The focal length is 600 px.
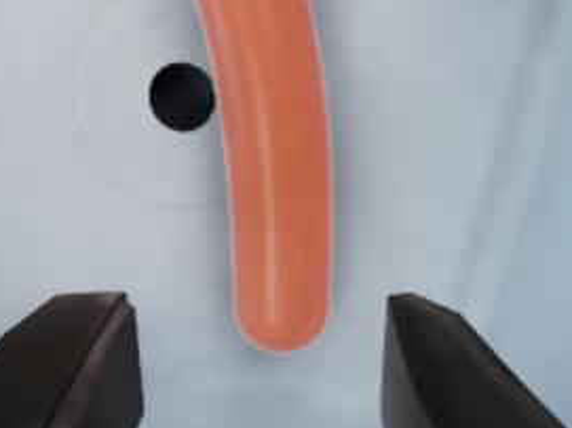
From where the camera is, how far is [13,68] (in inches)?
6.30

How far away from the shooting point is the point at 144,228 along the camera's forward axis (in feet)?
0.56

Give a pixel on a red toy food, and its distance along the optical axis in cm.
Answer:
[250, 17], 13.0 cm

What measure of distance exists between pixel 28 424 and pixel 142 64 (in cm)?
11.1

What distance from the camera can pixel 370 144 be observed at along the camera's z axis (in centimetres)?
16.4

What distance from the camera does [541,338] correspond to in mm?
149

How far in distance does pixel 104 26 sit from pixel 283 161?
62mm

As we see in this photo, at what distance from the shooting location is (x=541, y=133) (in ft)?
0.52

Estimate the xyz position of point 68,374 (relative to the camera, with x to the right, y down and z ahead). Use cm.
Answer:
(-2.8, 2.1, 7.9)

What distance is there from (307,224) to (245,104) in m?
0.03

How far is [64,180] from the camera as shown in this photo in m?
0.17

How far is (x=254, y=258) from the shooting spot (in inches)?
5.73

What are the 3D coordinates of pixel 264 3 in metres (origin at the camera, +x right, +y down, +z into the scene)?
(-0.004, -0.045, 0.129)

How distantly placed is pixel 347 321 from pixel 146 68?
0.09 m

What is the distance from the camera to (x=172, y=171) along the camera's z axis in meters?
0.17
